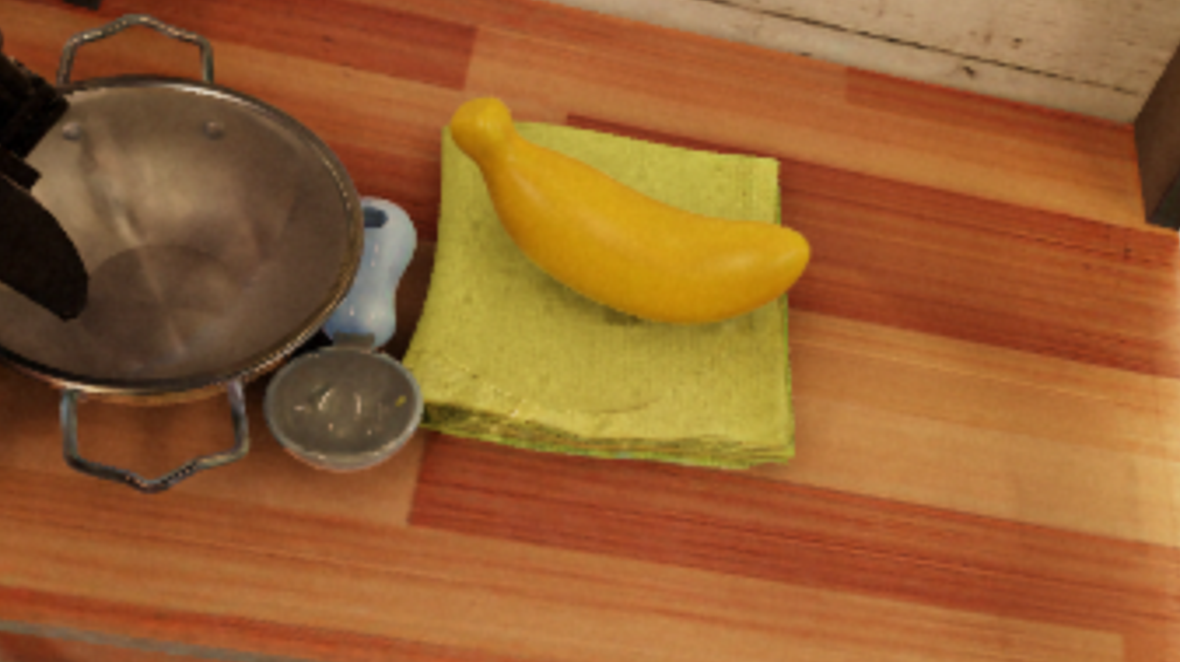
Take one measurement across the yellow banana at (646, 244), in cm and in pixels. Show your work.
Real size ≈ 8.0 cm
Edges: (479, 170), (773, 301)
Size in pixels = √((773 - 479)² + (301 - 170)²) = 322 px
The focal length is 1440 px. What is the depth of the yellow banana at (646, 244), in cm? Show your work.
Depth = focal length × real size / size in pixels = 1440 × 8.0 / 322 = 35.8 cm
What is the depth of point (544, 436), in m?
0.36
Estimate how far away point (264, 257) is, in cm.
37.1
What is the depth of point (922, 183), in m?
0.45
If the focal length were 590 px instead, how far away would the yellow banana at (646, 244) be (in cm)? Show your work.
Depth = focal length × real size / size in pixels = 590 × 8.0 / 322 = 14.7 cm
